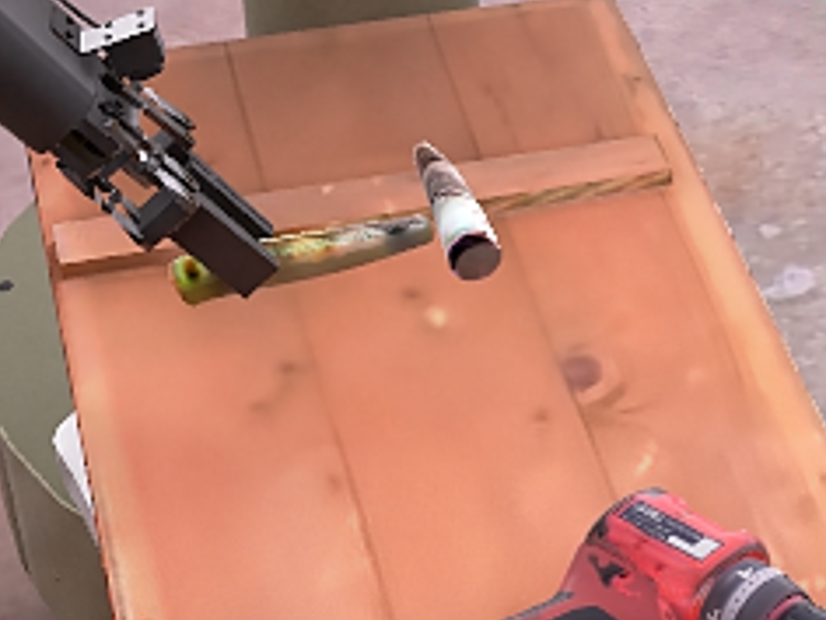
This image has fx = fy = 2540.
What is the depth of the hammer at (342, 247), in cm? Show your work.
Real size ≈ 7.7 cm
Edges: (276, 261), (433, 230)
Size in the image = √((433 - 276)² + (261 - 230)²) = 160 px
Depth = focal length × real size / size in the image = 2540 × 7.7 / 160 = 122.2 cm
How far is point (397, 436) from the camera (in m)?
1.307
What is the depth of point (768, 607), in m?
1.153
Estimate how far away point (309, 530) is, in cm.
125.6
